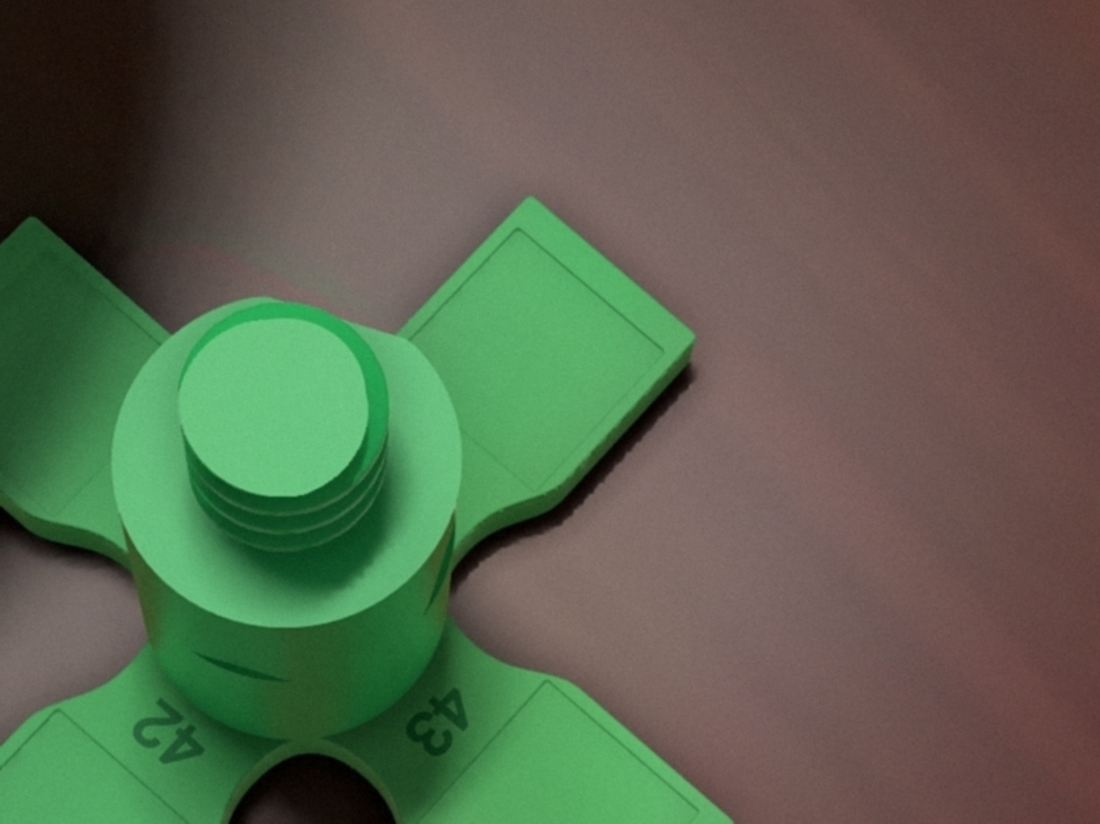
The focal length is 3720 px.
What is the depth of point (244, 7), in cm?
55.2
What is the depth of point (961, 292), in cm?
55.2
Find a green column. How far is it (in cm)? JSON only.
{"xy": [303, 463], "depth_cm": 42.3}
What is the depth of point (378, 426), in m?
0.429
